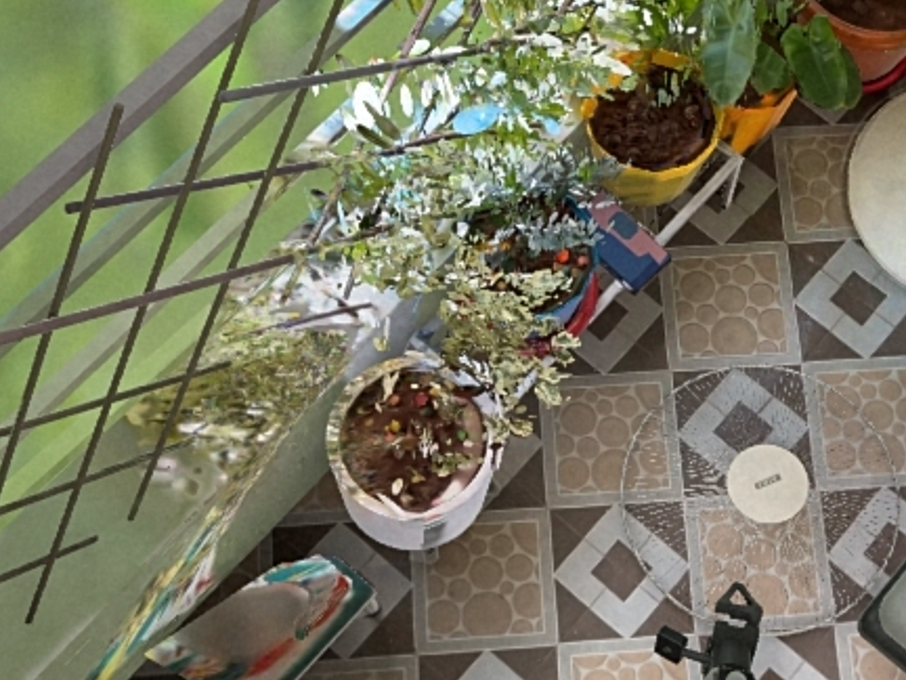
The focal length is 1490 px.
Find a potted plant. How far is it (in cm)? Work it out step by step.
Position in the image: (844, 85)
Edges: (705, 84), (830, 24)
Span in pixels = √((830 − 705)² + (84 − 24)²) = 139 px
Actual span ≈ 19.4 cm
Depth = focal length × actual span ÷ span in pixels = 1490 × 19.4 ÷ 139 = 208.0 cm
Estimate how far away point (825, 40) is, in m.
2.110
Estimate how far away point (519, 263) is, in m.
2.084
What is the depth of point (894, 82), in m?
2.544
